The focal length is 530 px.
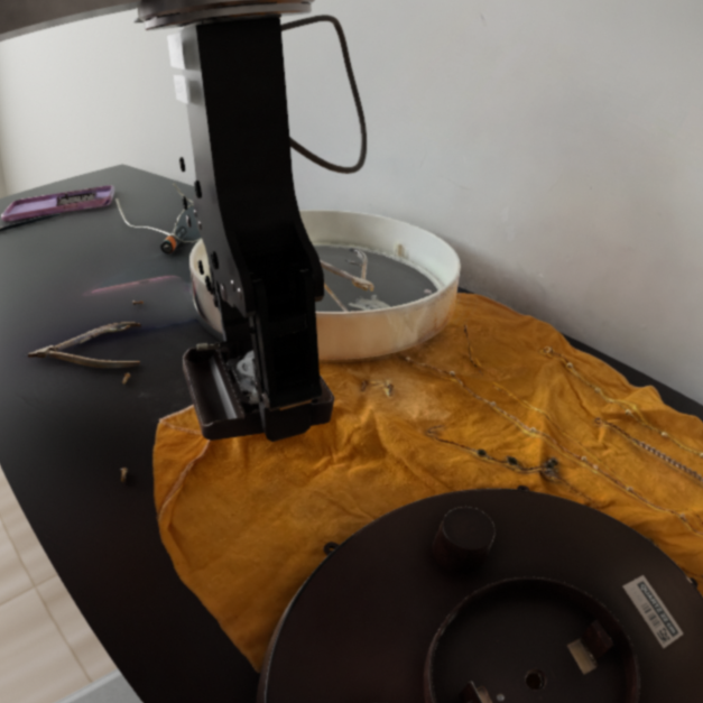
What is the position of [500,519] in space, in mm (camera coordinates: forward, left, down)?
(236, -73, 79)

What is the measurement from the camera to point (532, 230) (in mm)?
428

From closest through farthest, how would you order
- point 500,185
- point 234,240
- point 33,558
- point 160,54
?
point 234,240, point 500,185, point 160,54, point 33,558

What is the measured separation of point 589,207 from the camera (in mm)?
385

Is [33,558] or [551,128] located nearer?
[551,128]

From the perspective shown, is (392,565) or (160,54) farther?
(160,54)

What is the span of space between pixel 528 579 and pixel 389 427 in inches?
4.84

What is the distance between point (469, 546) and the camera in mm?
201

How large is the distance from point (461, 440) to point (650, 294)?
0.695 ft

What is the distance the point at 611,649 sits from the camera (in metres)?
0.176

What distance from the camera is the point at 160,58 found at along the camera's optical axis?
68.0 cm

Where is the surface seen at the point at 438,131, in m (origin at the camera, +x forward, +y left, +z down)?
(0.450, -0.085, -0.199)

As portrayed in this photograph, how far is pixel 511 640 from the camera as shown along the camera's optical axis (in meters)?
0.182

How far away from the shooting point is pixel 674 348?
37.4cm

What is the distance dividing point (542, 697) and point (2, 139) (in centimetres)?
201.4

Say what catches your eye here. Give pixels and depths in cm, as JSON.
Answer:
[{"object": "purple phone case", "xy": [38, 203], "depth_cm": 64.2}, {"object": "metal nippers", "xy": [126, 364], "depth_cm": 33.7}]

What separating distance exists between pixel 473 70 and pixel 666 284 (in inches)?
9.27

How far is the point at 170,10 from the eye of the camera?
0.118 meters
